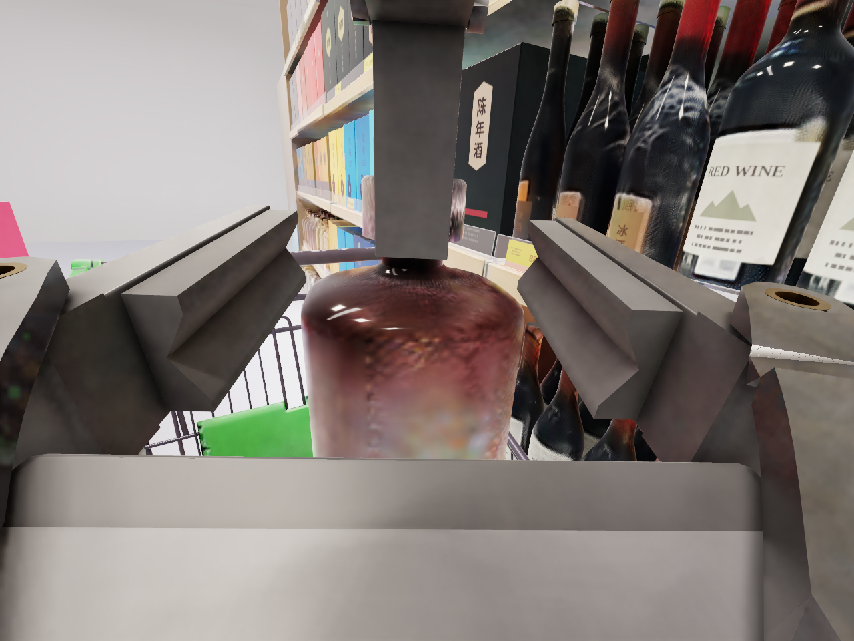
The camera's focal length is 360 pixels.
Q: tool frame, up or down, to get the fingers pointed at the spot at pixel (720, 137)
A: Up
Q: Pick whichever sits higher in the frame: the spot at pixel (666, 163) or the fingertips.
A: The spot at pixel (666, 163)
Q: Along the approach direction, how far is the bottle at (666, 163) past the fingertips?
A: 25.4 cm
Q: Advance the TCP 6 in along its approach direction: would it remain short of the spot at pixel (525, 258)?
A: Yep
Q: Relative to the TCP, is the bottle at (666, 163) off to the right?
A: Yep
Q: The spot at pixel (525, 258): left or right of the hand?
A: Right
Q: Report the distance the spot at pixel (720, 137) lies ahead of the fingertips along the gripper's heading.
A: 21.4 cm
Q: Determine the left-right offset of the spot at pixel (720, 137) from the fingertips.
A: Right 24.6 cm
